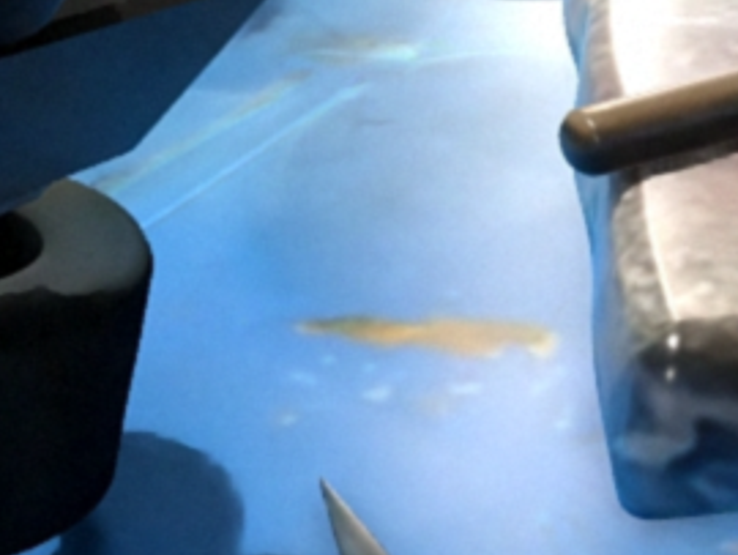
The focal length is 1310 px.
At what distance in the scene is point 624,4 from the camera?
64.9cm

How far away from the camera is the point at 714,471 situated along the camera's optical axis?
0.365 m

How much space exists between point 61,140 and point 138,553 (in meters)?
0.148

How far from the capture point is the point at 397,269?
53.2cm

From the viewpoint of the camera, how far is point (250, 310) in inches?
20.08

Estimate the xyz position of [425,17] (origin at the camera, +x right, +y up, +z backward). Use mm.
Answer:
(36, 165, -857)

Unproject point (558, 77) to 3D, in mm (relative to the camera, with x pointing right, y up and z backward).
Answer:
(105, 110, -735)

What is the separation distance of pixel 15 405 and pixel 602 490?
171 millimetres

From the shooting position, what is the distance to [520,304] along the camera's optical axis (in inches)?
19.50

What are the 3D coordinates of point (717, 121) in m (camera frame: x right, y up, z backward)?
(0.122, 0.054, -0.462)

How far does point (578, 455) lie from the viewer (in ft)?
1.318

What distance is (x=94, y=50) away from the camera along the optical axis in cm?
23.7

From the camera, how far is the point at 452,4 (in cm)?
87.9

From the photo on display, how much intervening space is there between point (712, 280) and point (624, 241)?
0.043 metres

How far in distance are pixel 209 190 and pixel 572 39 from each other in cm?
23.3

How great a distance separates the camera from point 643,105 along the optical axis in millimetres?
458
